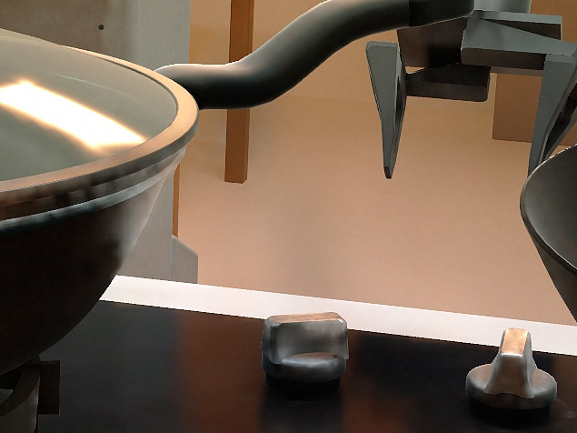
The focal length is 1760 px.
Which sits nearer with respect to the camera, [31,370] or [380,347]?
[31,370]

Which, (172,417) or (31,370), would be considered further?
(172,417)

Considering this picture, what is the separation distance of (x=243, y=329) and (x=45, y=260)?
1.001ft

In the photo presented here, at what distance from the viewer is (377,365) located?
840 mm

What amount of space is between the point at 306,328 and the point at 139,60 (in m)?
0.51

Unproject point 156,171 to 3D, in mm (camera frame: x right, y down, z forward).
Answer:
(-47, -16, 624)

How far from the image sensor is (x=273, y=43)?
80.2cm

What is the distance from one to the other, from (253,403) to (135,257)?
1.868 feet

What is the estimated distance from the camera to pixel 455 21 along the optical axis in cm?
108.0

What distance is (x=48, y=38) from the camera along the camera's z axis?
1.26m

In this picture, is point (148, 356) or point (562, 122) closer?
point (148, 356)

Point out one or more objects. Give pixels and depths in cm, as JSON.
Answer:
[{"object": "steel cooktop knob", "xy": [515, 399], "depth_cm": 76.9}, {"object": "glass pan lid", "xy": [62, 132], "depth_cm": 59.9}]

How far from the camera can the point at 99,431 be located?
744 mm

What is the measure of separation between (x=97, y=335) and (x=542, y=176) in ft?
1.06

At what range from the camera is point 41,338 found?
0.62m

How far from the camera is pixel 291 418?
76.8 cm

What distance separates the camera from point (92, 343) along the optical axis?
2.793ft

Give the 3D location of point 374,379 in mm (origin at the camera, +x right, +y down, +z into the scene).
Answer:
(40, 76, 820)
